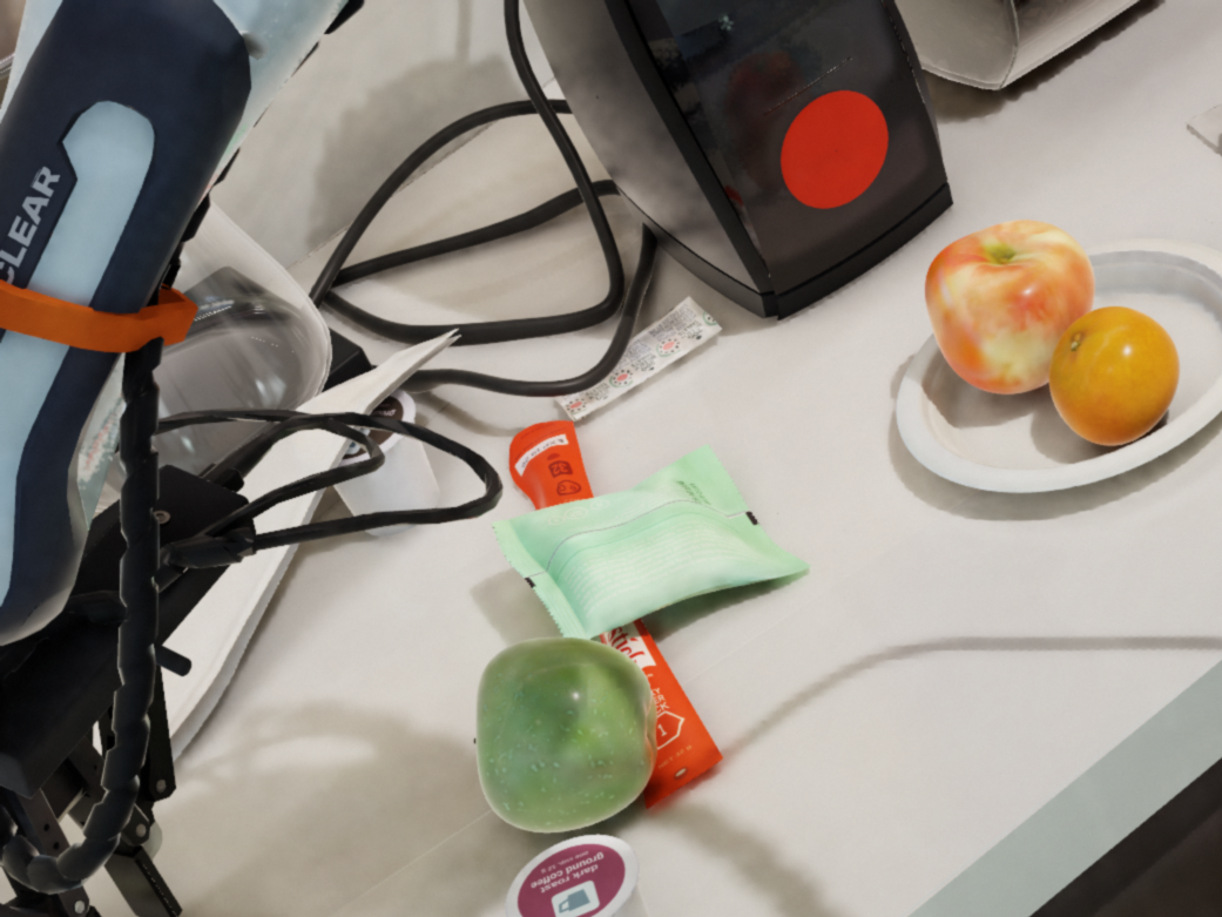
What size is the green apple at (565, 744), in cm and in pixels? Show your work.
True span ≈ 7.1 cm
Opposite edges: (565, 637), (565, 830)
Span in pixels = 830 - 637 = 193 px
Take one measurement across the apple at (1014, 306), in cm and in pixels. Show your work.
True span ≈ 6.6 cm
Opposite edges: (934, 333), (1095, 280)
Span in pixels = sqrt((1095 - 934)^2 + (333 - 280)^2) = 169 px
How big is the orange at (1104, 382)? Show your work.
True span ≈ 5.2 cm
Opposite edges: (1065, 422), (1161, 326)
Span in pixels = sqrt((1161 - 1065)^2 + (422 - 326)^2) = 136 px
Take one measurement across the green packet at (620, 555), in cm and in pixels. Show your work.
True span ≈ 9.5 cm
Opposite edges: (532, 588), (748, 509)
Span in pixels = sqrt((748 - 532)^2 + (588 - 509)^2) = 230 px
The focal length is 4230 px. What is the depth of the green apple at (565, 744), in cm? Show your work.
Depth = focal length * true span / span in pixels = 4230 * 7.1 / 193 = 155.6 cm
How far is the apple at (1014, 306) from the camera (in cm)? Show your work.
Depth = focal length * true span / span in pixels = 4230 * 6.6 / 169 = 165.2 cm
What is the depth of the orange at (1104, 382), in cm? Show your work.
Depth = focal length * true span / span in pixels = 4230 * 5.2 / 136 = 161.7 cm
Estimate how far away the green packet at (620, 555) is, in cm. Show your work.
Depth = focal length * true span / span in pixels = 4230 * 9.5 / 230 = 174.7 cm
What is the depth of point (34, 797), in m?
1.526
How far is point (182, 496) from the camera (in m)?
1.477
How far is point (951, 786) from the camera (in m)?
1.521
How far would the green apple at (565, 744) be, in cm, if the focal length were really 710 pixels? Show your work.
Depth = focal length * true span / span in pixels = 710 * 7.1 / 193 = 26.1 cm
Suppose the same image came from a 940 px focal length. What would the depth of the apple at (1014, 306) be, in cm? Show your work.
Depth = focal length * true span / span in pixels = 940 * 6.6 / 169 = 36.7 cm
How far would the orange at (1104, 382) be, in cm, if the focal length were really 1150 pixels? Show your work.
Depth = focal length * true span / span in pixels = 1150 * 5.2 / 136 = 44.0 cm
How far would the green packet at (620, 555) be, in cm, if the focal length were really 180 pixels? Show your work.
Depth = focal length * true span / span in pixels = 180 * 9.5 / 230 = 7.4 cm
